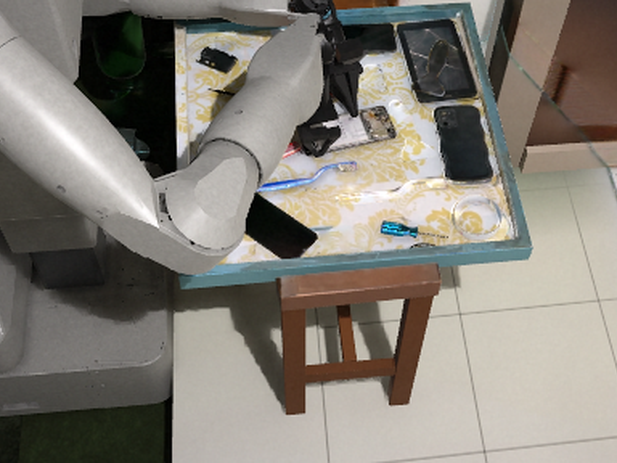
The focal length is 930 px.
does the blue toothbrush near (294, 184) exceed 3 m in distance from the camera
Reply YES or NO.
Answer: NO
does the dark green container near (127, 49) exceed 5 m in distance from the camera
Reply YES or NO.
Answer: NO
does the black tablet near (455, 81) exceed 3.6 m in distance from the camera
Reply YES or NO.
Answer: NO
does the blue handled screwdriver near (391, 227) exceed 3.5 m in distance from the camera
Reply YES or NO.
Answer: NO
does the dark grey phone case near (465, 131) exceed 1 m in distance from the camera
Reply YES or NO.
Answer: YES
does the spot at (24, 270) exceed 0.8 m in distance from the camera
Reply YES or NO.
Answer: YES
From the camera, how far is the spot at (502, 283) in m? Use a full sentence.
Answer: The distance between the lens and the spot at (502, 283) is 2.02 m.
